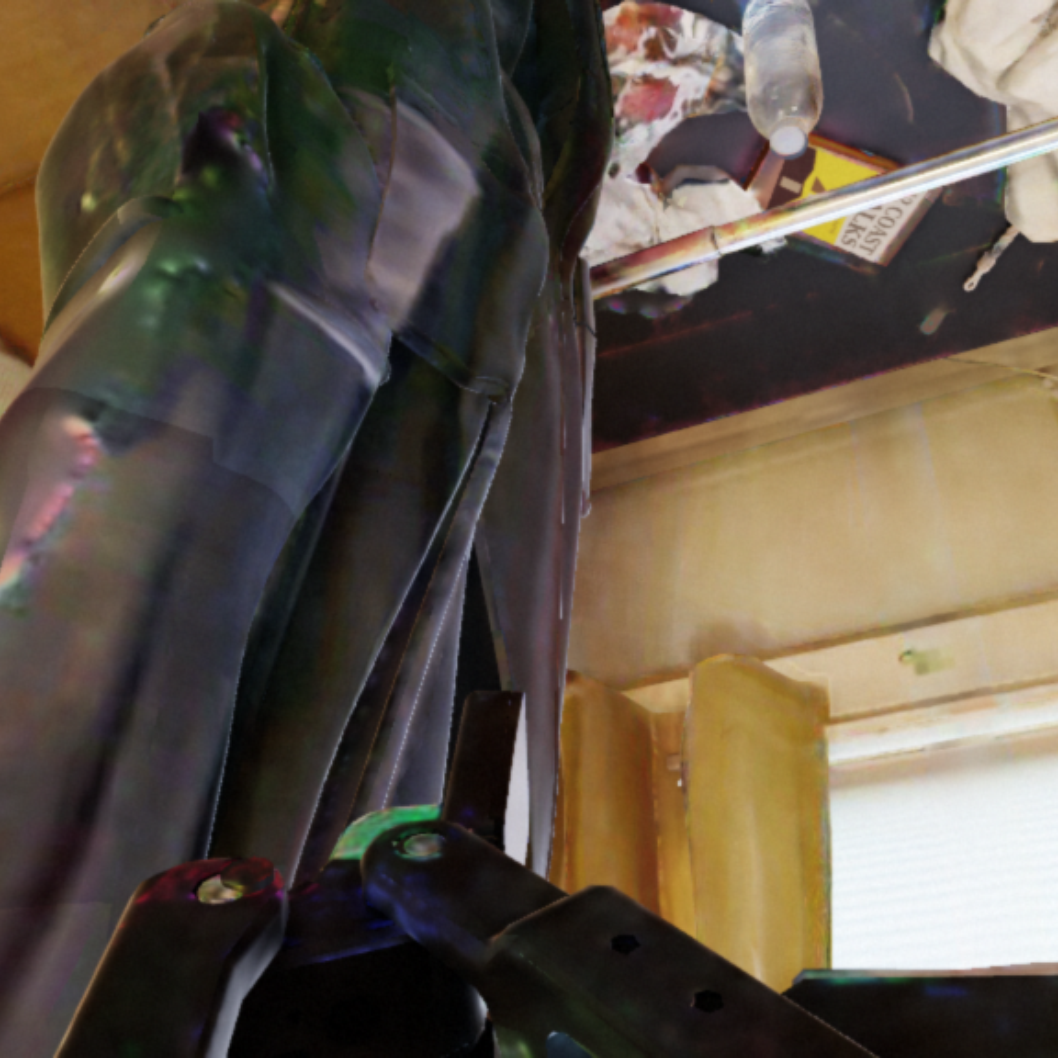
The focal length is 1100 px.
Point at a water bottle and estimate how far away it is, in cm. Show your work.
Pixel: (794, 92)
Opposite edges: (744, 70), (819, 66)
Span in the image = √((819 − 744)² + (70 − 66)²) = 75 px
Actual span ≈ 6.3 cm
Depth = focal length × actual span / span in the image = 1100 × 6.3 / 75 = 92.4 cm
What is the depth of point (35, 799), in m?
0.29
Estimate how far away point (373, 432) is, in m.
0.48
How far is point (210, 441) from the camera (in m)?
0.38
